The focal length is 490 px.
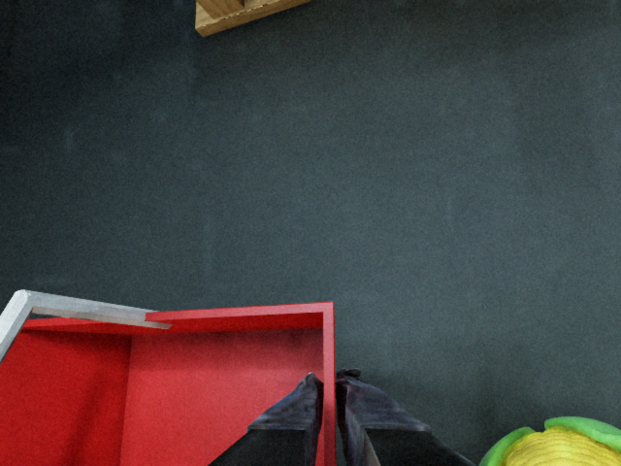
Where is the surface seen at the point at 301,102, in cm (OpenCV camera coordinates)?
(-0.5, -6.5, 24.5)

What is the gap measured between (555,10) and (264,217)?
0.505 ft

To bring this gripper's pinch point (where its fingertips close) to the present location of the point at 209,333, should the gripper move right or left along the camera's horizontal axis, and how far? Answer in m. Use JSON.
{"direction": "left", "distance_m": 0.040}

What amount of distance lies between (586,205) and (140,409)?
178 mm

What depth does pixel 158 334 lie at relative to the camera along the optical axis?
0.178 meters

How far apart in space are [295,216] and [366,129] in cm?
5.2

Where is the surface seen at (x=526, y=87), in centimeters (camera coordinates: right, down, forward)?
(8.8, -5.9, 20.1)

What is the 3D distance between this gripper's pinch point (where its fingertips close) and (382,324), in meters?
0.084

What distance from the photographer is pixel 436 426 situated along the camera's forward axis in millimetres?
185

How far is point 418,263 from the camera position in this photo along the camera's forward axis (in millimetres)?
202

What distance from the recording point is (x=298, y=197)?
0.232 meters

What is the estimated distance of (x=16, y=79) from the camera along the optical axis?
348 mm

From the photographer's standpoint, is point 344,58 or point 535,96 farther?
point 344,58

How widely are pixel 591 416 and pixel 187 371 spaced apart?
5.42 inches

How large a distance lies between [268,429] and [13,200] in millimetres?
296

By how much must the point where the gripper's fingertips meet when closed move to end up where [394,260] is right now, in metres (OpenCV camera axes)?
(0.031, -0.026, 0.085)

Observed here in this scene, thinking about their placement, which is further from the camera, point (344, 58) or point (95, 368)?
point (344, 58)

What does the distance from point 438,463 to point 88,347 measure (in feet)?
0.441

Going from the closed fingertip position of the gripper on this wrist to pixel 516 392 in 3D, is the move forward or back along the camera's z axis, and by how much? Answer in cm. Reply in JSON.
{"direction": "forward", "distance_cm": 5.5}

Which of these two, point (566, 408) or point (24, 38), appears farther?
point (24, 38)

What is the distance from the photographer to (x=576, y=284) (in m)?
0.177

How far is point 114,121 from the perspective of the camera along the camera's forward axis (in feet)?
0.972

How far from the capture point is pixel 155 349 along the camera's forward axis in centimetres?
17.7

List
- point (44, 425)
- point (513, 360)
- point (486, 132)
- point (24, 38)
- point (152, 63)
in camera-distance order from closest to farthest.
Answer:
point (44, 425), point (513, 360), point (486, 132), point (152, 63), point (24, 38)

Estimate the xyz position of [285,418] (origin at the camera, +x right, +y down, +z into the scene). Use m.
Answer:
(-0.005, 0.036, 0.096)

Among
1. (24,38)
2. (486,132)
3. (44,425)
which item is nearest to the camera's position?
(44,425)

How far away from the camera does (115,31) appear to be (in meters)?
0.316
